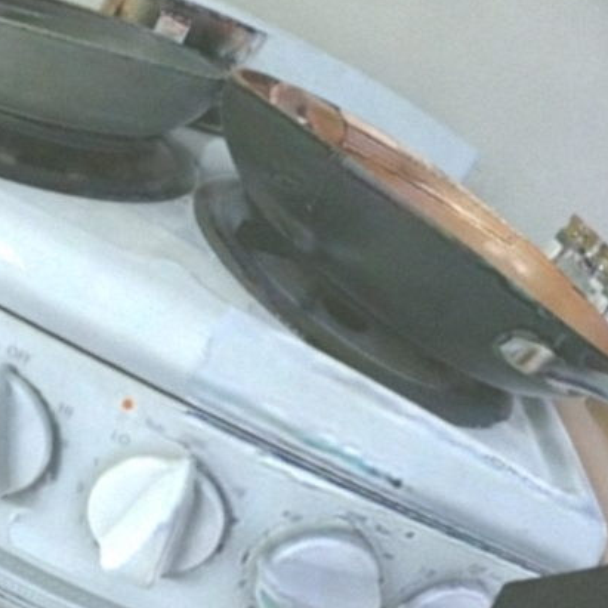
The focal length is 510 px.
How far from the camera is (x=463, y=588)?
0.621ft

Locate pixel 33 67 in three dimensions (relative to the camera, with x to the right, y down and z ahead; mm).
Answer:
(-108, -104, 176)

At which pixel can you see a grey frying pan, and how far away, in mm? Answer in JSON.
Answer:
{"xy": [62, 80], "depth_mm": 186}

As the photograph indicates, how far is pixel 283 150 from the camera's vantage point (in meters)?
0.192

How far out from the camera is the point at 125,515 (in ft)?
0.518

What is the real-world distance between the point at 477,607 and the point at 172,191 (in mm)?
256

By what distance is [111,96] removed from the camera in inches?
8.00

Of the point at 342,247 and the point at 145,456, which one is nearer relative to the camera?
the point at 145,456

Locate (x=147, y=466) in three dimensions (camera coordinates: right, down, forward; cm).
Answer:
(-5.2, 5.5, 15.9)

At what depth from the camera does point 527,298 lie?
170 mm

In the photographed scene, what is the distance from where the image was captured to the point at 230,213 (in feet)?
0.938

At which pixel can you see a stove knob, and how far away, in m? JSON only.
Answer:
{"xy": [160, 499], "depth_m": 0.151}

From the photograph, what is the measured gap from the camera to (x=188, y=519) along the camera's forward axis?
162 millimetres

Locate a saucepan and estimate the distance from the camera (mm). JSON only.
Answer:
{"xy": [221, 37], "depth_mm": 388}

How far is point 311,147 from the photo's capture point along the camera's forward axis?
0.183m

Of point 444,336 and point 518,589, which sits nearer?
point 518,589

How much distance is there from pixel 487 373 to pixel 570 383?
0.040 metres

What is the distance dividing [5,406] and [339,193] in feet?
0.455

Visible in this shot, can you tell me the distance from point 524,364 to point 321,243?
93 mm
